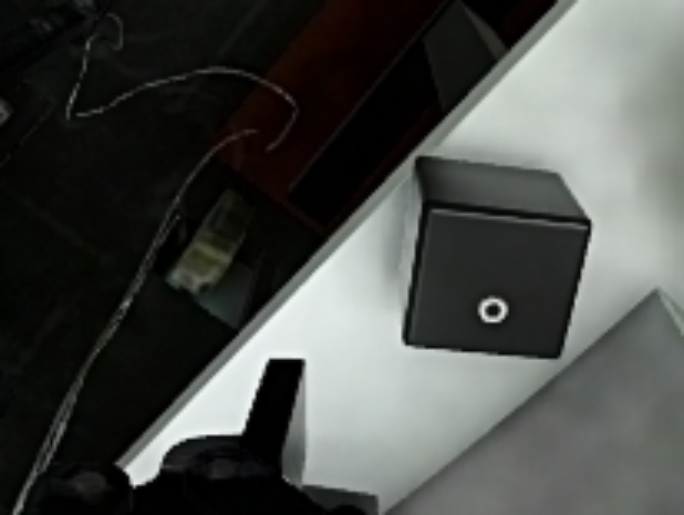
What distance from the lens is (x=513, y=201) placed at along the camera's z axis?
0.362m

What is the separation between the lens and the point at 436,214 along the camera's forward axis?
35.0cm

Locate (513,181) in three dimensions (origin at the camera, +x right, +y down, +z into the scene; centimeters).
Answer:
(8.1, -3.6, 38.8)

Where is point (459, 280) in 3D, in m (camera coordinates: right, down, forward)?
(0.052, 0.010, 0.364)

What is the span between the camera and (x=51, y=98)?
3.595ft

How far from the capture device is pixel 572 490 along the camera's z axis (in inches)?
15.48

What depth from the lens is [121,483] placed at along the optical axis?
10.8 centimetres

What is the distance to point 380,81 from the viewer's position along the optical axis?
105.3cm

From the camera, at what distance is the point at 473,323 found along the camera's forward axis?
14.71 inches

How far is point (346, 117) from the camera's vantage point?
109.5 centimetres

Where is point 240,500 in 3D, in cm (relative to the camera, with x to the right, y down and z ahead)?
(-1.3, 3.2, 10.5)

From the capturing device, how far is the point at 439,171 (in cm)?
39.0
